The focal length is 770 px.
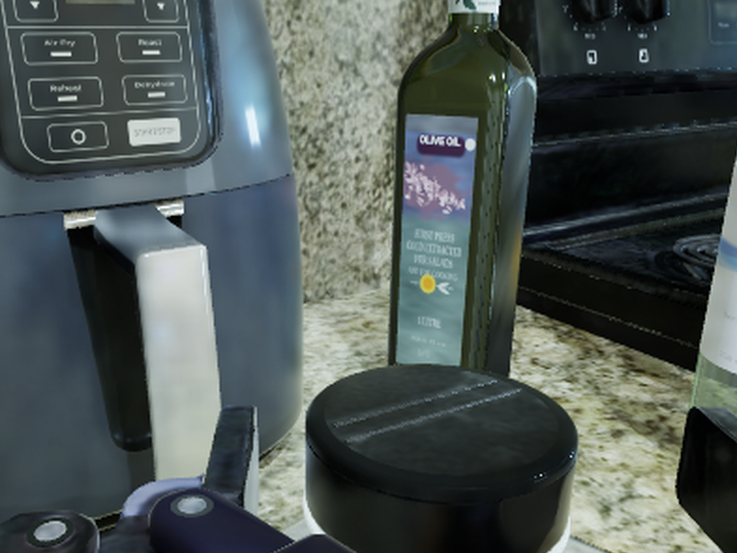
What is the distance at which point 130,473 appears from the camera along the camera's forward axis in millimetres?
359

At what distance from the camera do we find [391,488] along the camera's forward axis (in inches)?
5.24

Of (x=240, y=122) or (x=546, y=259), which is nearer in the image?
(x=240, y=122)

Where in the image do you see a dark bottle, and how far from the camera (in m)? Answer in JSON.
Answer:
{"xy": [454, 302], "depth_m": 0.507}

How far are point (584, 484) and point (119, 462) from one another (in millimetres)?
259

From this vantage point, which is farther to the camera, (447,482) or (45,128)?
(45,128)

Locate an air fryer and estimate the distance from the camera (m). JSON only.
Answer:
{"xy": [115, 19], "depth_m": 0.308}

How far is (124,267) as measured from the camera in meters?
0.290

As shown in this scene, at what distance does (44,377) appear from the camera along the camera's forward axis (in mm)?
322

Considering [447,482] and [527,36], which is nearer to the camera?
[447,482]

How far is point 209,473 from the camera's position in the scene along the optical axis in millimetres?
120

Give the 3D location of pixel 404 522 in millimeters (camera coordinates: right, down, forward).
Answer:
(6, 43, 134)

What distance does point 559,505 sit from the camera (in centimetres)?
14.3

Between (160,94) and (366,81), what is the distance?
41.1 centimetres

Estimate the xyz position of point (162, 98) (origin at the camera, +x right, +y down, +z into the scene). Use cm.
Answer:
(-8.7, -7.5, 32.3)

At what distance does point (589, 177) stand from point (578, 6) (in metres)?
0.169

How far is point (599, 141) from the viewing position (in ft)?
2.604

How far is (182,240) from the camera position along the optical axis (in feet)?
0.958

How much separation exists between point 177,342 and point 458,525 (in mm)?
181
